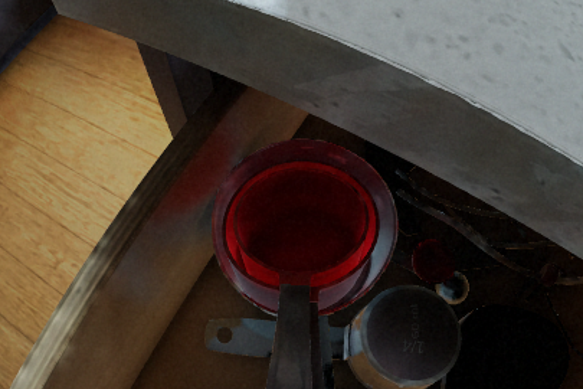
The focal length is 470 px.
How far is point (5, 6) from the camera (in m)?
1.020
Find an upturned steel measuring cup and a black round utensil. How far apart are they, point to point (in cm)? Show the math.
Upturned steel measuring cup: at (416, 322), depth ≈ 20.6 cm
Black round utensil: at (534, 346), depth ≈ 22.1 cm
Difference in the image plane ≈ 6.9 cm
Depth difference = 22.1 - 20.6 = 1.5 cm
Straight-line distance = √(difference in the image plane² + depth difference²) = √(6.9² + 1.5²) = 7.1 cm
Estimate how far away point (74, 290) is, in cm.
15.1
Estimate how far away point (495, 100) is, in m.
0.102
